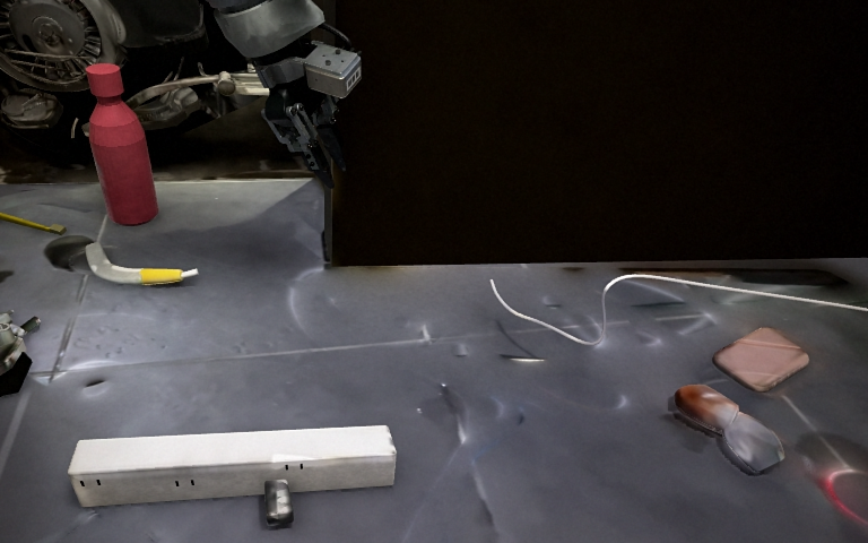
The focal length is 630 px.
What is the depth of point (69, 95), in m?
1.169
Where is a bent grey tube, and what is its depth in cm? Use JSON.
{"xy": [98, 261], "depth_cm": 80.1}
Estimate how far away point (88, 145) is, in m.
1.286
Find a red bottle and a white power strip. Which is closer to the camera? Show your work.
Red bottle: pixel (119, 191), depth ≈ 85.3 cm
White power strip: pixel (296, 462), depth ≈ 55.2 cm
Comparison: 55.2 < 85.3
Answer: white power strip
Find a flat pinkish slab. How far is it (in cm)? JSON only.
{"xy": [760, 369], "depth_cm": 76.7}
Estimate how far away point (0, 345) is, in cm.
65.7
